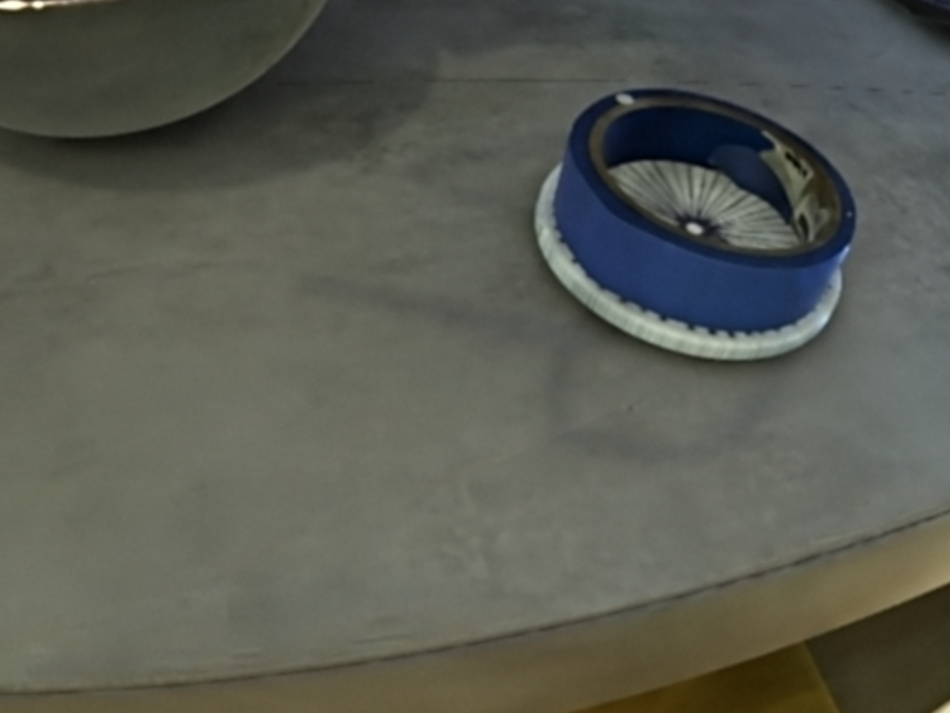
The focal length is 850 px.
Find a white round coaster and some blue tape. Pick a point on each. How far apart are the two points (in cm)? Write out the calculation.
White round coaster: pixel (593, 299), depth ≈ 24.3 cm
Blue tape: pixel (695, 297), depth ≈ 23.1 cm
Difference across the image ≈ 2.7 cm
Depth difference = 24.3 − 23.1 = 1.2 cm
Straight-line distance = √(difference across the image² + depth difference²) = √(2.7² + 1.2²) = 3.0 cm
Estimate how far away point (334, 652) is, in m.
0.16
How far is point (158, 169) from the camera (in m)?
0.26
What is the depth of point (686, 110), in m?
0.29
